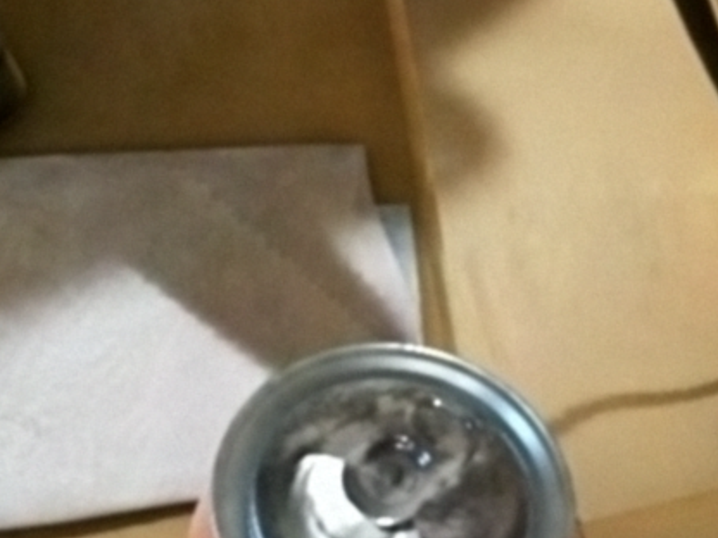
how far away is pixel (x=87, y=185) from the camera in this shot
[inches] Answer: 8.9 inches
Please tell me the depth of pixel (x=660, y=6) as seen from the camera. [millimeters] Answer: 355 millimeters
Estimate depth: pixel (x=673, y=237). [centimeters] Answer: 30.8 centimeters
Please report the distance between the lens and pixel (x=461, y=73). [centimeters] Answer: 29.1 centimeters
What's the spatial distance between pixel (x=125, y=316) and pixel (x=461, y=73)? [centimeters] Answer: 20.3 centimeters
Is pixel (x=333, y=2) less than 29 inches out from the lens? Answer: yep
